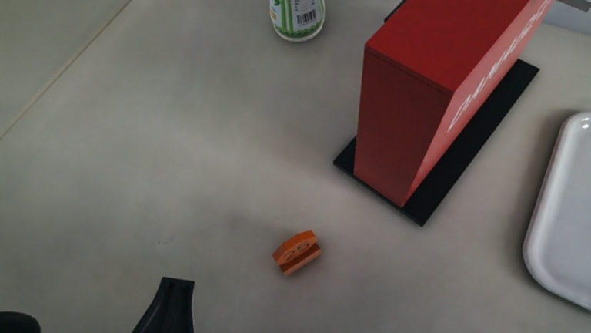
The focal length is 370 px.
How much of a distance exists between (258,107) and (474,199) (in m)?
0.255

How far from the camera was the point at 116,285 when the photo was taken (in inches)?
14.33

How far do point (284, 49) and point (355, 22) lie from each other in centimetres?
10.0

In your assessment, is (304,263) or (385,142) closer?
(385,142)

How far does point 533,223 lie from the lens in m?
0.335

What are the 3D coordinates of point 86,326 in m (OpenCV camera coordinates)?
(-0.200, 0.153, 0.350)

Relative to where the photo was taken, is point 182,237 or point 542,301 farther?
point 182,237

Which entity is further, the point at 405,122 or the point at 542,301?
the point at 542,301

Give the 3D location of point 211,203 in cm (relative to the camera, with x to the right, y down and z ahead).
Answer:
(-9.0, 3.9, 39.1)

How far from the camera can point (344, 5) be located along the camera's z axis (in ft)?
1.625

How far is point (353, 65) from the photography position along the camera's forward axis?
45.0 centimetres

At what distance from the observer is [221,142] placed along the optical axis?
0.423 metres

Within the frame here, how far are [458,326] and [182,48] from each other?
45.2 centimetres

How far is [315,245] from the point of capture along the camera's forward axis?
13.32 inches

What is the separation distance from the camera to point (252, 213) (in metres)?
0.381

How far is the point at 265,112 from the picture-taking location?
43.4 centimetres

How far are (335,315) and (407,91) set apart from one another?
8.41 inches
